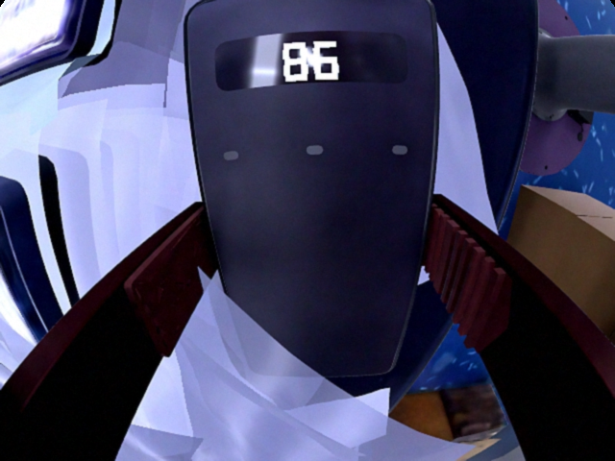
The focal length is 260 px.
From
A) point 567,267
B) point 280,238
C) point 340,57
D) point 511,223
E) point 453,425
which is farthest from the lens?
point 453,425

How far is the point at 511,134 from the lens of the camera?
0.108 meters

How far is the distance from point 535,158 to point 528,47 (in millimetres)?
627

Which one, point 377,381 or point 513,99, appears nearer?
point 513,99

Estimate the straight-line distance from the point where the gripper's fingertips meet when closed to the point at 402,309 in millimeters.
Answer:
39

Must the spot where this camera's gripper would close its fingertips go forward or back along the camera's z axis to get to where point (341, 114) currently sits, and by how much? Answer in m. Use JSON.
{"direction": "back", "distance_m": 0.024}

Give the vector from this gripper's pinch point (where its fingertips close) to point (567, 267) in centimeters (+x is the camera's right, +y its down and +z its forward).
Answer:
(85.4, 12.2, 47.3)

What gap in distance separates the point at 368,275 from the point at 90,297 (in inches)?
2.78

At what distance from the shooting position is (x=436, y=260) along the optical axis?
0.066 m

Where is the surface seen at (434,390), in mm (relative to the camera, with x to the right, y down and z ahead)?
(875, 1099, 1420)

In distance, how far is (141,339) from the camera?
43 mm

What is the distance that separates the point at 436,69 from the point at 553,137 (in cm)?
77.7

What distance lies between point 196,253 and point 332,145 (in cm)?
4.5

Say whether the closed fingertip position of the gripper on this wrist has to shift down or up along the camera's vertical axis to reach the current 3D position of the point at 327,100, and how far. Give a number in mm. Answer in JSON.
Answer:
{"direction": "up", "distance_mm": 30}

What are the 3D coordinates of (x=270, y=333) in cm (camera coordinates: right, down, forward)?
(-1.3, 3.8, 9.0)

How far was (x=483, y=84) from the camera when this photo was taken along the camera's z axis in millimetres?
98

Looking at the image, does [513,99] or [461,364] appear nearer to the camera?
[513,99]

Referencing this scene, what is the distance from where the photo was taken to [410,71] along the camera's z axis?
0.051m

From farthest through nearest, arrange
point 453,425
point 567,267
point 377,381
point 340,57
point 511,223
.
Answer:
point 453,425
point 511,223
point 567,267
point 377,381
point 340,57

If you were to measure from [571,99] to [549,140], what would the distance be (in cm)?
18.8

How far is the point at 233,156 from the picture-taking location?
0.204 feet

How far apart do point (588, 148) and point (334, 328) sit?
1.544m

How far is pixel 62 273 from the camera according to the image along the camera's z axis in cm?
6.3

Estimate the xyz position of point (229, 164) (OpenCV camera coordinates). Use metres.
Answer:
(-0.020, -0.017, 0.063)

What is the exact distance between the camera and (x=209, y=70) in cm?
5.3

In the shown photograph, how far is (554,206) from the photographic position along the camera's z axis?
0.622 metres

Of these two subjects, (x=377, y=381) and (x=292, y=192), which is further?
(x=377, y=381)
